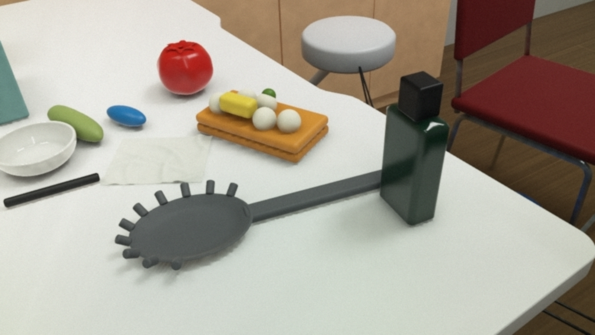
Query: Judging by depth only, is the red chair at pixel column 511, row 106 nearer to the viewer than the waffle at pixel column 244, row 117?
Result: No
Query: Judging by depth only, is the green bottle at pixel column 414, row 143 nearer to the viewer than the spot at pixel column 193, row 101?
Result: Yes
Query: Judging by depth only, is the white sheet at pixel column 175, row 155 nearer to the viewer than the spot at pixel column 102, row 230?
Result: No
